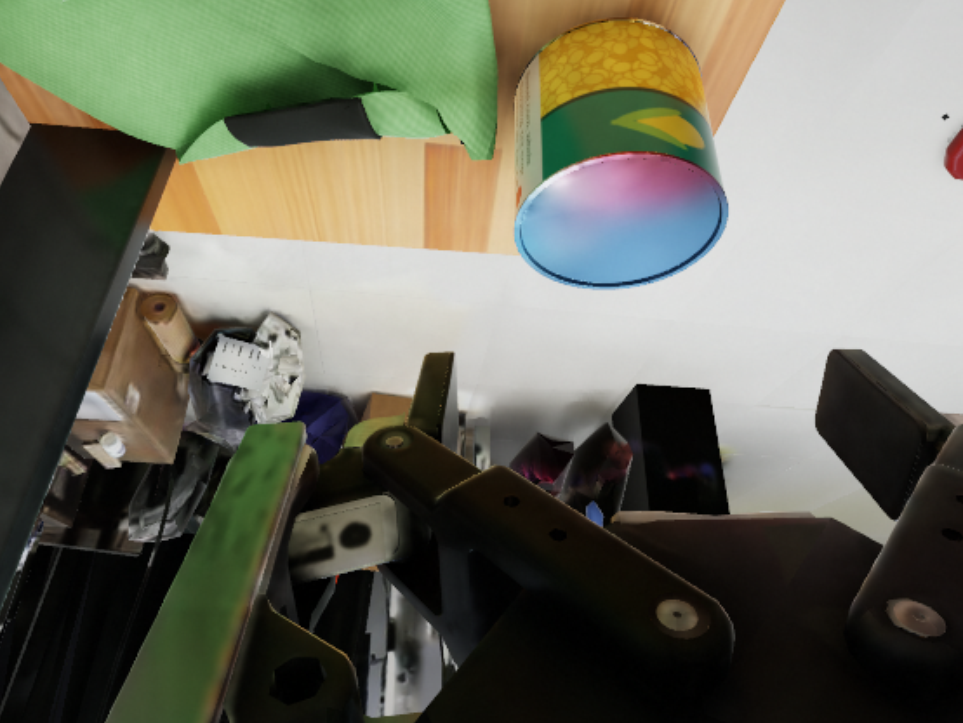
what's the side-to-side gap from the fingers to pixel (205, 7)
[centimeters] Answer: 12.2 cm left
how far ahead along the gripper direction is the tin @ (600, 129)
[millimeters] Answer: 34 mm
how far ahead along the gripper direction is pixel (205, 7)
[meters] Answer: 0.063 m
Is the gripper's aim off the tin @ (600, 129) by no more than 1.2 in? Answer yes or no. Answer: No
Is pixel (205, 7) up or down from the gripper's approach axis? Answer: Up
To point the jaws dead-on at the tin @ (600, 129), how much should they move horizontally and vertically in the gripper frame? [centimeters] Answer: 0.7 cm left, 5.3 cm up
